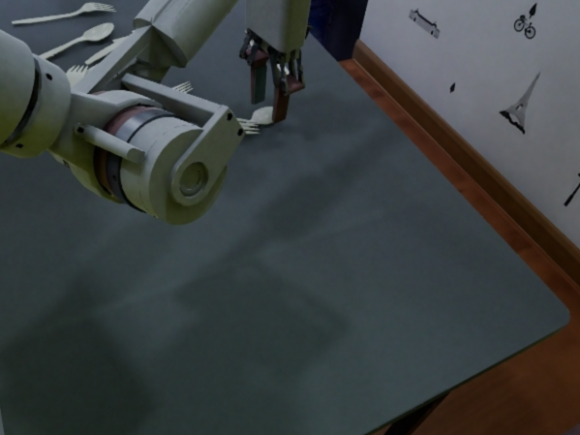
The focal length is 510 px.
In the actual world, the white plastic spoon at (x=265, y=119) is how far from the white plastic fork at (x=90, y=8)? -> 39.9 centimeters
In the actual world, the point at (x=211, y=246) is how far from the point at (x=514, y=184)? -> 137.6 centimeters
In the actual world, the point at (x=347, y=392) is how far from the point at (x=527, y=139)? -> 134.6 centimeters
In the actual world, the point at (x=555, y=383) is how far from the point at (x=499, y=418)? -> 20.4 centimeters
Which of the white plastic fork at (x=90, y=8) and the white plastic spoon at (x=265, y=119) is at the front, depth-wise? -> the white plastic spoon
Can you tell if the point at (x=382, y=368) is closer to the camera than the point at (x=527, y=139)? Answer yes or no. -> yes
